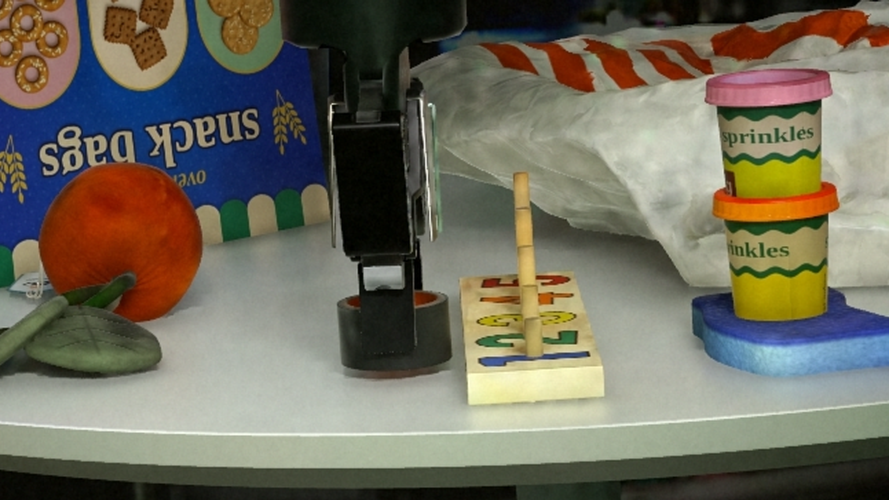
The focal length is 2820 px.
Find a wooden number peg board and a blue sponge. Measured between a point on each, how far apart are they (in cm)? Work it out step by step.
Wooden number peg board: pixel (505, 316), depth ≈ 120.6 cm
Blue sponge: pixel (725, 335), depth ≈ 113.7 cm
Offset across the image ≈ 8.6 cm
Depth offset = 120.6 - 113.7 = 6.9 cm
Distance = √(offset across the image² + depth offset²) = √(8.6² + 6.9²) = 11.0 cm
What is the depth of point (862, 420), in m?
1.06
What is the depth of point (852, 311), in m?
1.15
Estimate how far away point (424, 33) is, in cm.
111.3
